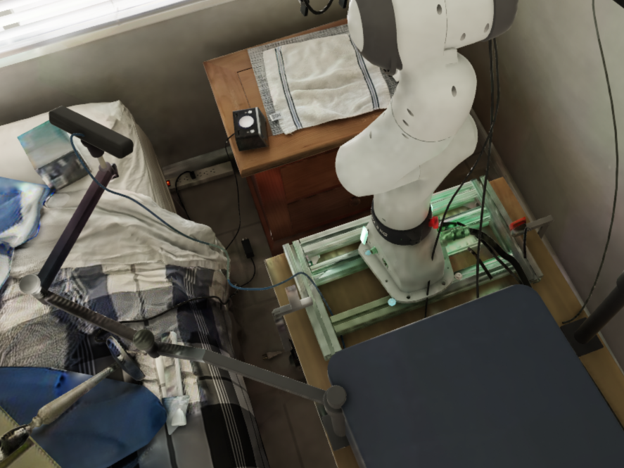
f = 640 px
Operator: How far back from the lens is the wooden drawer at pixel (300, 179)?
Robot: The range from the camera to the wooden drawer at pixel (300, 179) is 1.89 meters.
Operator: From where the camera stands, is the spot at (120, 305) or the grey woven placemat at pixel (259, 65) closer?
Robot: In the depth comparison of the spot at (120, 305) and the grey woven placemat at pixel (259, 65), the closer one is the spot at (120, 305).
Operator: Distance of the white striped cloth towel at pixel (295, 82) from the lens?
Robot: The camera is separated from the white striped cloth towel at pixel (295, 82) by 1.81 meters.
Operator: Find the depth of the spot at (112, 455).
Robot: The estimated depth of the spot at (112, 455) from the camera is 1.32 meters.
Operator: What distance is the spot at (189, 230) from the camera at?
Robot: Seen from the camera, the spot at (189, 230) lies at a depth of 1.66 meters.
